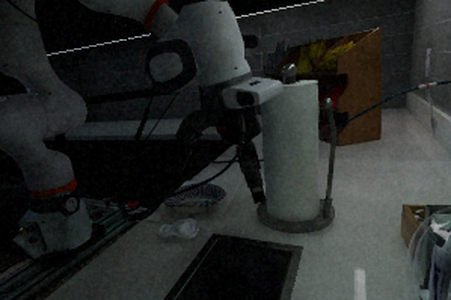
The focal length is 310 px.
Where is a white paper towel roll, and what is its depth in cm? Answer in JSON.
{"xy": [296, 121], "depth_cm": 58.2}
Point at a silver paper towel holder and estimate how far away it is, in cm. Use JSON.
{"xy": [281, 226], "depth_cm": 63.5}
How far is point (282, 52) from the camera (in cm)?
159.8
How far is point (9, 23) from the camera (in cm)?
63.2
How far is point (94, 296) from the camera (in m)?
0.52
